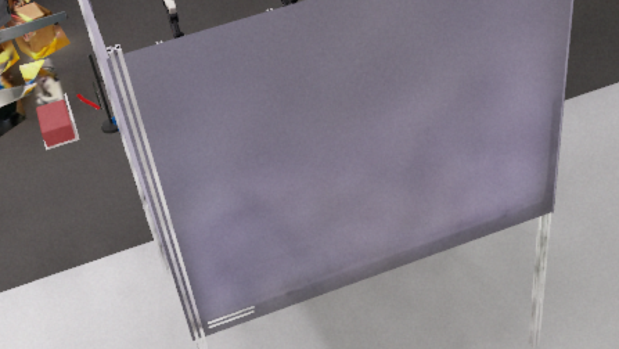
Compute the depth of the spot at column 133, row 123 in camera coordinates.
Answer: about 199 cm
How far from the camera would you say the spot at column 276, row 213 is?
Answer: about 233 cm
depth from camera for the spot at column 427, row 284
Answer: about 350 cm
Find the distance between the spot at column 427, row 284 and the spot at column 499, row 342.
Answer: about 40 cm
